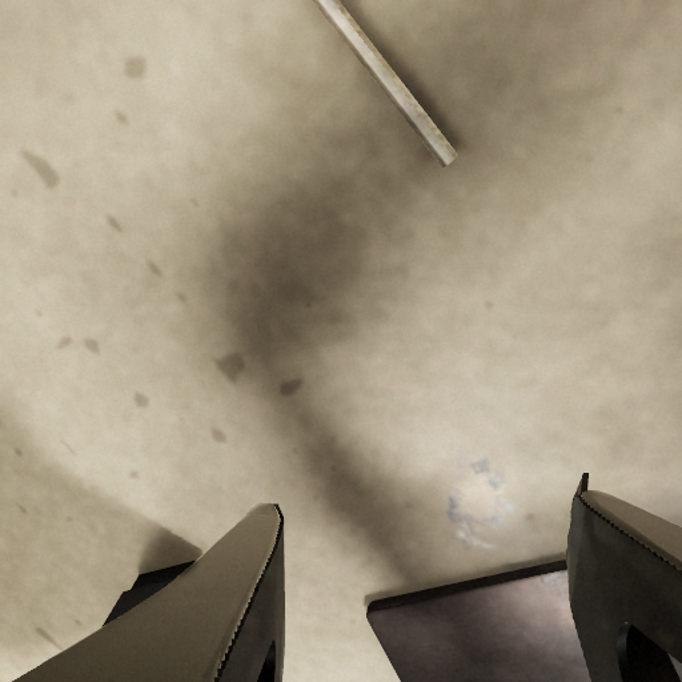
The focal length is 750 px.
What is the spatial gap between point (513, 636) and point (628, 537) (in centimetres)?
31.9

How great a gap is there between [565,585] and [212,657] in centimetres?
33.2

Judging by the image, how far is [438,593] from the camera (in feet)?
1.21

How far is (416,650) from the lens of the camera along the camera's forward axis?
0.39m

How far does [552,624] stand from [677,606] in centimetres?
32.0

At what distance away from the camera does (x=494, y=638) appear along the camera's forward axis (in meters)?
0.37

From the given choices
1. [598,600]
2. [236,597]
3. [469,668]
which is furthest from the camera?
[469,668]

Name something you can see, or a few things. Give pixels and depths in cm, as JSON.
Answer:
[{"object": "long rod", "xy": [364, 48], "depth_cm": 26.7}]

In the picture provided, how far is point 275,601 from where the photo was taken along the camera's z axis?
0.268ft

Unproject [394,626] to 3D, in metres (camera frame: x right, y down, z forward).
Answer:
(0.028, 0.146, 0.380)

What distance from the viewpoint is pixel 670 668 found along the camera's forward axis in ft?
0.28

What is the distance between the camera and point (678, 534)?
0.08 m

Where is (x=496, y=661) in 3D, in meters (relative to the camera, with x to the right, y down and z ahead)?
(0.079, 0.163, 0.378)

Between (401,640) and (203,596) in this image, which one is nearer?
(203,596)

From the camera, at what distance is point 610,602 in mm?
86

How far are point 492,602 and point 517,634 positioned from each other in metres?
0.02

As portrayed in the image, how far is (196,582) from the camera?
6.8 centimetres

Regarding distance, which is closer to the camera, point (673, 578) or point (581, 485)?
point (673, 578)
